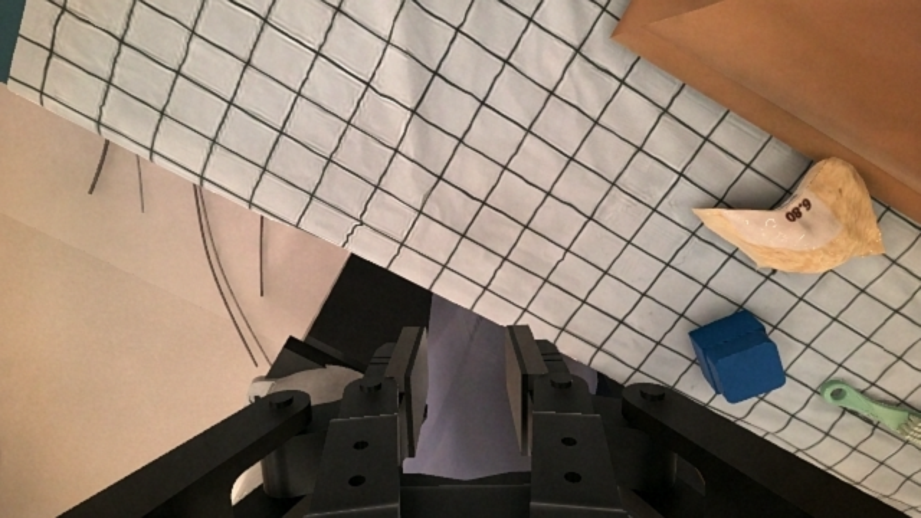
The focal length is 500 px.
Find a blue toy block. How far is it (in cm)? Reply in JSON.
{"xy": [741, 356], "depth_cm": 46.8}
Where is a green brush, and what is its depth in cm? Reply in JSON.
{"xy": [891, 413], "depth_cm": 54.6}
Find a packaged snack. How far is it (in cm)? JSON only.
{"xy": [783, 236], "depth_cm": 43.2}
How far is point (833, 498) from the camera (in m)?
0.07
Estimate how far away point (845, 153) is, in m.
0.40
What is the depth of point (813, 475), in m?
0.08
